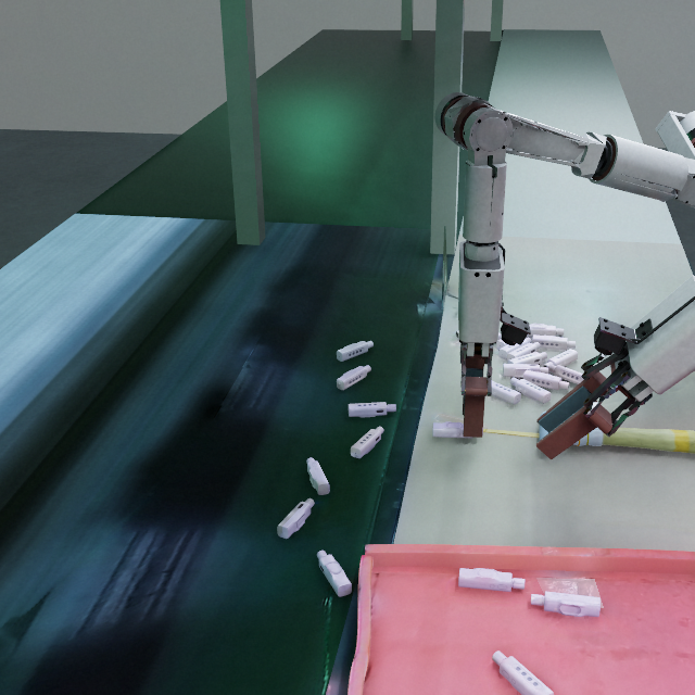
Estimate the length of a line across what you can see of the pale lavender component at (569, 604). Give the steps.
Actual size ~ 5.6 cm
Edge pixels: (531, 600), (600, 608)
Size in pixels = sqrt((600 - 531)**2 + (608 - 600)**2) = 69 px
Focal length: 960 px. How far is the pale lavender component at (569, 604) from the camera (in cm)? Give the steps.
Depth = focal length * actual size / size in pixels = 960 * 5.6 / 69 = 77.9 cm
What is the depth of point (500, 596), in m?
0.823
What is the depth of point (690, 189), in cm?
105.6
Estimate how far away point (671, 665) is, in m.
0.749
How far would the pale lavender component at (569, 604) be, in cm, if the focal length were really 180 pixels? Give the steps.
Depth = focal length * actual size / size in pixels = 180 * 5.6 / 69 = 14.6 cm
